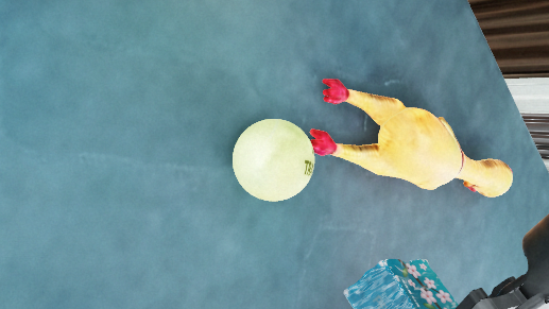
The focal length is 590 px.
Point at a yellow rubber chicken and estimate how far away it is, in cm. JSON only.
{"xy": [410, 144], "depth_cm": 56.4}
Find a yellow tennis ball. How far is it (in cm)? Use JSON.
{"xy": [270, 147], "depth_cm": 44.8}
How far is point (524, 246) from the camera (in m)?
0.37
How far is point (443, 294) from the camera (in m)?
0.46
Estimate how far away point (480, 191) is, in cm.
73.0
